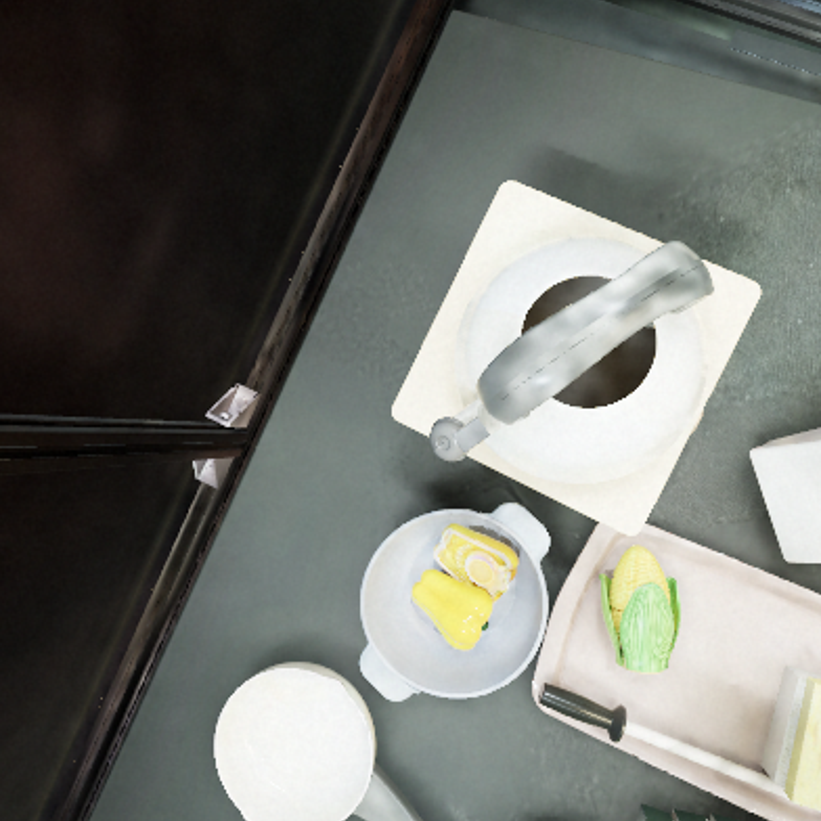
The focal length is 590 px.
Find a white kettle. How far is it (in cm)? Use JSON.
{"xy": [585, 344], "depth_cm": 20.0}
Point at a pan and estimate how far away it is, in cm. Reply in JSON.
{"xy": [271, 771], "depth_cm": 44.7}
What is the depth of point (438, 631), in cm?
43.2
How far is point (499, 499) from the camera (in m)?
0.433
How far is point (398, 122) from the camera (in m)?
0.454
